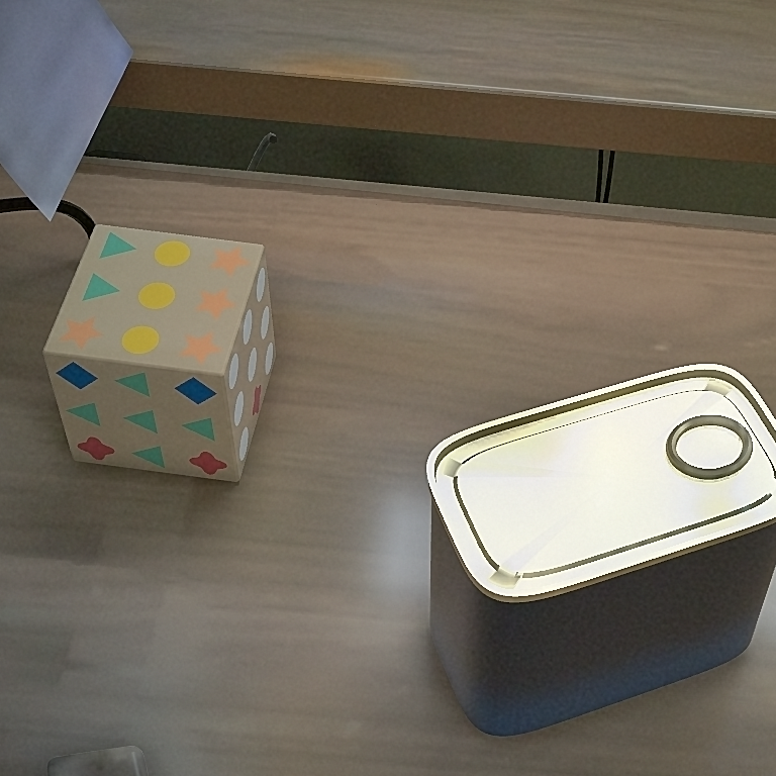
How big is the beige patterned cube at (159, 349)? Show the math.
True size ≈ 7.8 cm
Edges: (144, 469), (175, 233)
Size in the image = √((175 - 144)² + (469 - 233)²) = 238 px
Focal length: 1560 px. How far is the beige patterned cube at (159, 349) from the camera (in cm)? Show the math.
Depth = focal length · true size / size in the image = 1560 · 7.8 / 238 = 51.1 cm
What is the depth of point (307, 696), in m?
0.468
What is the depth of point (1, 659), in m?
0.471
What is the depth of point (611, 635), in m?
0.432
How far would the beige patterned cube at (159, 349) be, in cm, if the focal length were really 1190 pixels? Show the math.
Depth = focal length · true size / size in the image = 1190 · 7.8 / 238 = 39.0 cm
